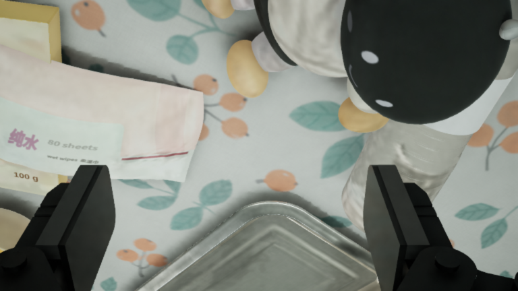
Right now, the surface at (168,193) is 29.4 cm from the gripper tips.
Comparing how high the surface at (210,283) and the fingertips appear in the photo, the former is lower.
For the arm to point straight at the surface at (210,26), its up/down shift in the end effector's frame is 1.4 cm down.
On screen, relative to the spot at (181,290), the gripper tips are higher.
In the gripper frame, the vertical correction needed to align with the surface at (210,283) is 27.9 cm down.
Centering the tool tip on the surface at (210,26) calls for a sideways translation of 2.5 cm to the left.
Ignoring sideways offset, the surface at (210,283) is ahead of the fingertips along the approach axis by 25.2 cm.
